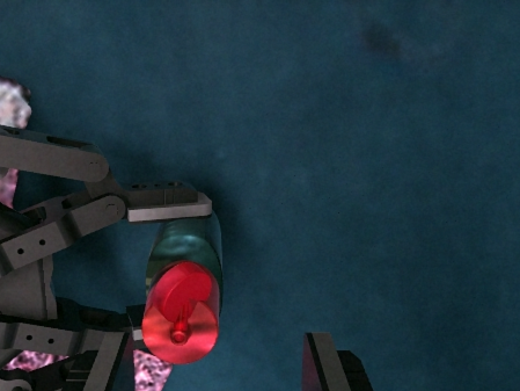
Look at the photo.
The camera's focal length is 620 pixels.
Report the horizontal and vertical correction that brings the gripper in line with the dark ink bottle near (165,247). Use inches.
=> left by 0.9 inches, up by 0.2 inches
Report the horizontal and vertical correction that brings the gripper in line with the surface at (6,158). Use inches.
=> left by 3.2 inches, up by 1.6 inches
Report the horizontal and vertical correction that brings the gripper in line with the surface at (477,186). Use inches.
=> right by 5.2 inches, up by 0.4 inches
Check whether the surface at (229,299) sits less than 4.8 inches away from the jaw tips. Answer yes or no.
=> no
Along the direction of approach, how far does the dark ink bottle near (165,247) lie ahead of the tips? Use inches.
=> 3.3 inches
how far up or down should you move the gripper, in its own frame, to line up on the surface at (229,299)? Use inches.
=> down by 2.2 inches
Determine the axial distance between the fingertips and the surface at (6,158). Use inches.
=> 3.3 inches
